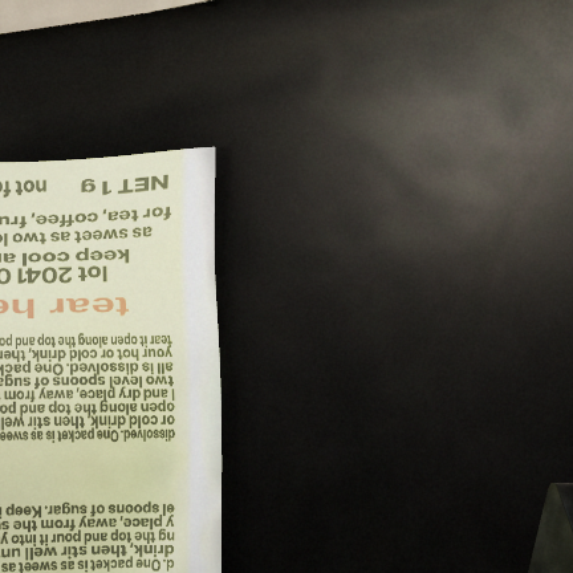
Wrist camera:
| remaining end effector advance to the point at (541,476) | 3.7 cm. |
| the point at (500,154) approach depth from the fingertips | 6.6 cm. |
| the point at (500,154) left or right of hand | Right. |
| sideways offset of the point at (541,476) from fingertips | Right by 6.2 cm. |
